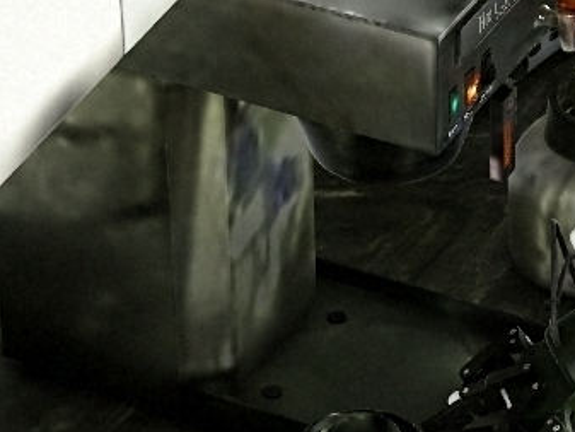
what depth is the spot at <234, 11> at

9.4 feet.

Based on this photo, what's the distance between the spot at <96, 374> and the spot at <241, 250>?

0.6 feet.

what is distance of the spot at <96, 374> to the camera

10.4 feet.

